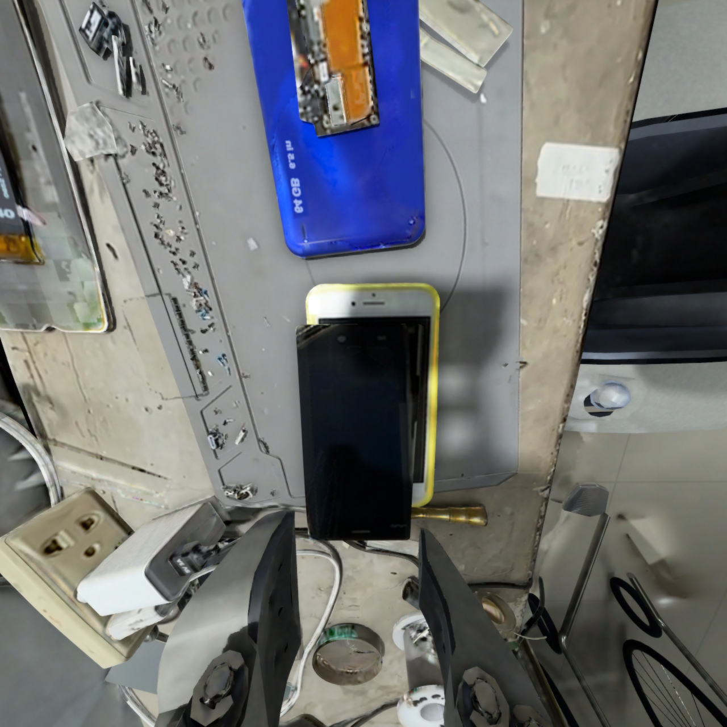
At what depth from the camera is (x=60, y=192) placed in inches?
4.61

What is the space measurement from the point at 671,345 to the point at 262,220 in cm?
58.7

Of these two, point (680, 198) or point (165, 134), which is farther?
point (680, 198)

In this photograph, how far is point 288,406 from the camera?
5.81 inches

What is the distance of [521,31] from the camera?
0.343 ft

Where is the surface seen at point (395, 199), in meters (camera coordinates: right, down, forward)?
(0.016, -0.082, 0.108)

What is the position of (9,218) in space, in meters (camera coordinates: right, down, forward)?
(-0.192, -0.079, 0.118)

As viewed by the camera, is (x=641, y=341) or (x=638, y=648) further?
(x=638, y=648)

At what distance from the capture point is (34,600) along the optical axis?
0.438 feet

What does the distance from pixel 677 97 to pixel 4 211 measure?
2.062ft

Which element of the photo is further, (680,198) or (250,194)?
(680,198)

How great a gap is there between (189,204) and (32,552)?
230 mm

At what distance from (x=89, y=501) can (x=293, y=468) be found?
0.503 ft

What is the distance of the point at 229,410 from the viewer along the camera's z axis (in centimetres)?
14.8

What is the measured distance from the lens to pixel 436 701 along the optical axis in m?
0.154

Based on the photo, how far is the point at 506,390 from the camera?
0.144 metres

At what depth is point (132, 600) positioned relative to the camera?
123 millimetres
